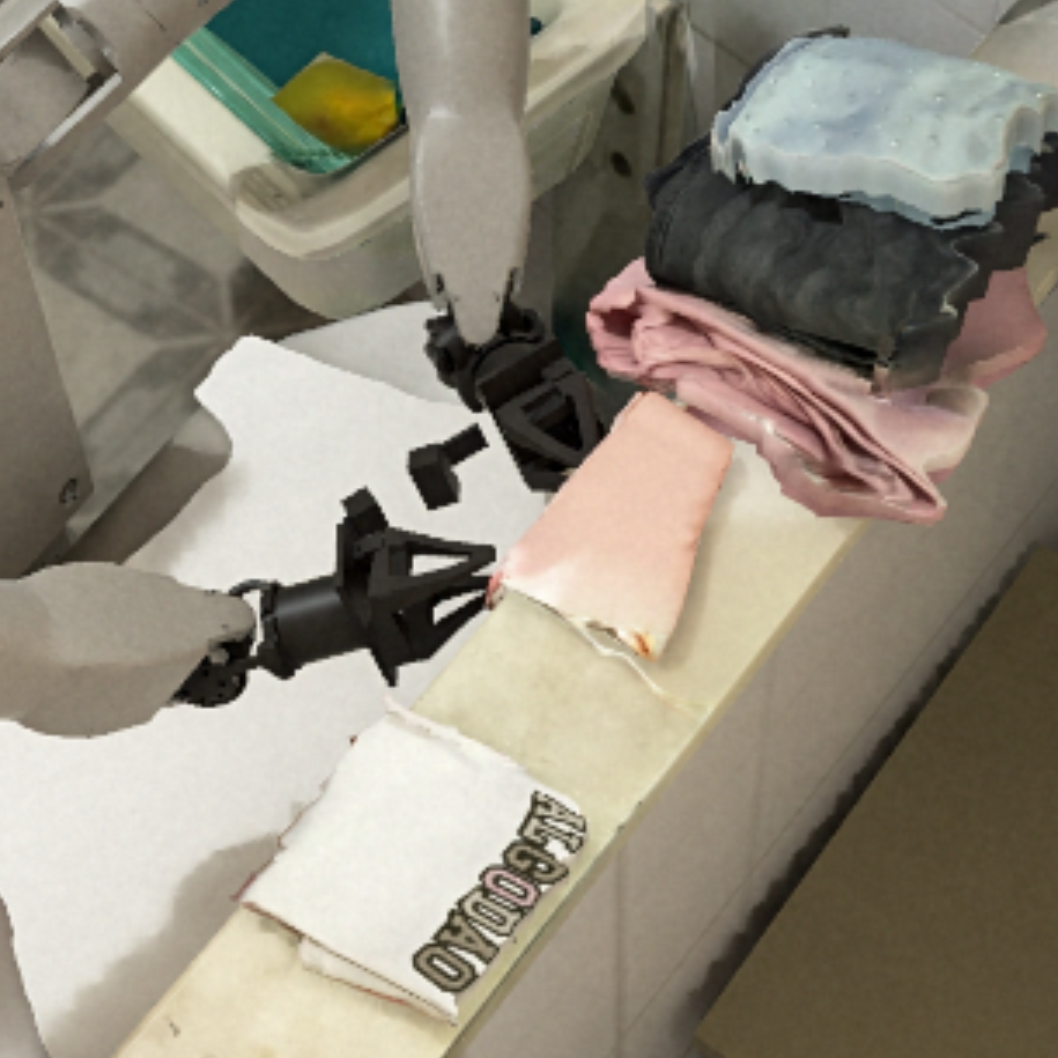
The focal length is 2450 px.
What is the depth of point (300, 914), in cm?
147.8
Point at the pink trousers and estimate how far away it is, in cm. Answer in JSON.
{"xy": [823, 435], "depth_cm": 158.9}
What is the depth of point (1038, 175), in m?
1.545
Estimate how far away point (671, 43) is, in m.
2.305
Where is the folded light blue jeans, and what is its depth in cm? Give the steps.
Pixel: (945, 147)
Edges: (746, 93), (1029, 161)
Span in the image = √((1029 - 746)² + (161 - 93)²) = 291 px
True span ≈ 18.2 cm
Distance from the camera = focal length · true span / span in the image = 2450 · 18.2 / 291 = 153.2 cm
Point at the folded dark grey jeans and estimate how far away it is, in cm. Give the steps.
Pixel: (900, 286)
Edges: (646, 265), (1022, 265)
Span in the image = 1022 - 646 = 376 px
True span ≈ 23.9 cm
Distance from the camera = focal length · true span / span in the image = 2450 · 23.9 / 376 = 155.7 cm
